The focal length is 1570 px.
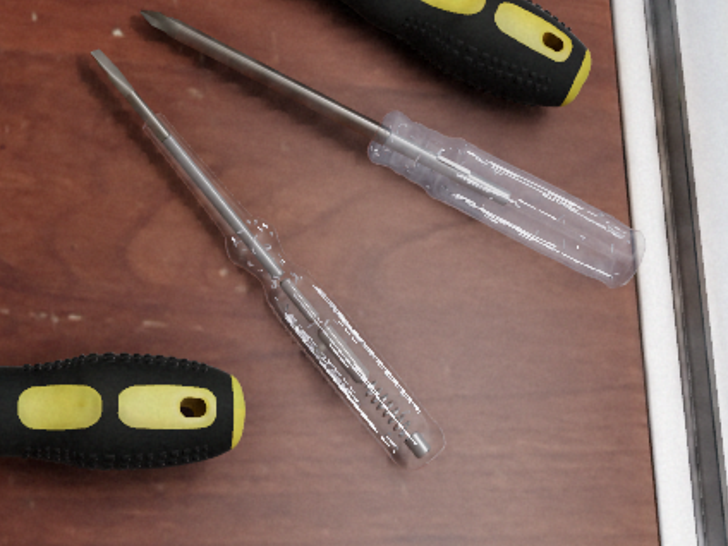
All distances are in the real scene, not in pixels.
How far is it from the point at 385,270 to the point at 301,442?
52 mm

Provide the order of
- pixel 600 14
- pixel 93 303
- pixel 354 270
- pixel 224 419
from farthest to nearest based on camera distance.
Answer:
pixel 600 14, pixel 354 270, pixel 93 303, pixel 224 419

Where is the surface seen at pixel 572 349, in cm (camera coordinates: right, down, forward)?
(5.4, 2.0, 41.1)

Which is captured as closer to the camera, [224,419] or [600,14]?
[224,419]

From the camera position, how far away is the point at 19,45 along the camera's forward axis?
39.2cm

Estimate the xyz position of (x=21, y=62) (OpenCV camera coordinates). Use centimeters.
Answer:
(-8.5, -5.2, 39.0)

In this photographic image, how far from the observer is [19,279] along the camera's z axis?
1.217ft

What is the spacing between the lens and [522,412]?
15.74 inches

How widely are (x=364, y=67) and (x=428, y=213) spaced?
0.04m

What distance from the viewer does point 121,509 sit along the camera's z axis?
35.9cm

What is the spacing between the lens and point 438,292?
404 millimetres

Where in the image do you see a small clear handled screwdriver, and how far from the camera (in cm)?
(380, 411), 37.3 cm

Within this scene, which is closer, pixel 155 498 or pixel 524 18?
pixel 155 498

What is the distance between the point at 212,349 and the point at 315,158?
60 mm

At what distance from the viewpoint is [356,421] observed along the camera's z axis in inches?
15.15

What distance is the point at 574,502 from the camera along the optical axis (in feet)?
1.30

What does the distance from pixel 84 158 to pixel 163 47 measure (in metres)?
0.04

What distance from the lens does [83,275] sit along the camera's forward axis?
37.6 cm
